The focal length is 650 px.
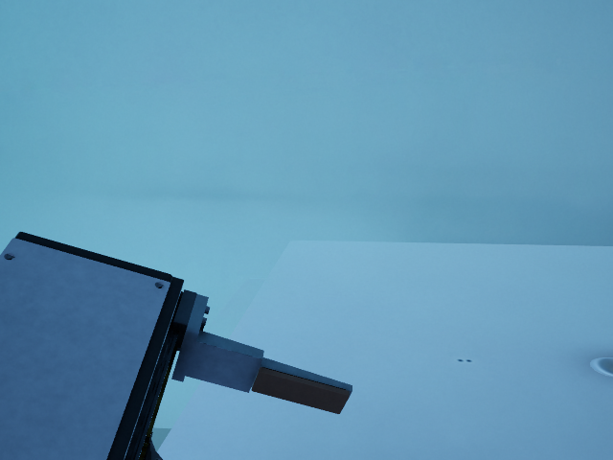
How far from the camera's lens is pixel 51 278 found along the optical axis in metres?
0.297

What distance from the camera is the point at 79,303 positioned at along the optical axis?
0.955ft

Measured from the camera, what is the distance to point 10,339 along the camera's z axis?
265 mm

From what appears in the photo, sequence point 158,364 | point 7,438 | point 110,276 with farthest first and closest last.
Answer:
point 110,276
point 158,364
point 7,438

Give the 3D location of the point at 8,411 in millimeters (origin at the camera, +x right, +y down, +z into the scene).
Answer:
(-110, 67, 240)

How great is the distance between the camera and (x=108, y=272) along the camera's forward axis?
311mm

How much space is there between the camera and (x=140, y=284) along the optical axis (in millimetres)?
312

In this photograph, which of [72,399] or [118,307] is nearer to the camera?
[72,399]

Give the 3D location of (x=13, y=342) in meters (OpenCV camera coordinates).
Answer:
(-0.119, 0.046, 0.264)

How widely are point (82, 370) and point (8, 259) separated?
7.4 cm

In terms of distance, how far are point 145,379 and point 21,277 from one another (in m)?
0.076

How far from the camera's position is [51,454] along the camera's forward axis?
9.17 inches

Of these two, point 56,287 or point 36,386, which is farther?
point 56,287

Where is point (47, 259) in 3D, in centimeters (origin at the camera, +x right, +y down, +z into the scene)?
(-12.1, 1.4, 30.6)

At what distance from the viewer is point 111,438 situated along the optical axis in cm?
24.5

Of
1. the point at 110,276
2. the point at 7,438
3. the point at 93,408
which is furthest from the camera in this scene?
the point at 110,276

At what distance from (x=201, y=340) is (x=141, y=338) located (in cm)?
3.2

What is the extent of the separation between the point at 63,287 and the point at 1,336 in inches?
1.50

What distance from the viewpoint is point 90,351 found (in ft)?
0.895

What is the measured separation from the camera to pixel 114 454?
0.240 metres

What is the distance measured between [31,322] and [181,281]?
73 millimetres
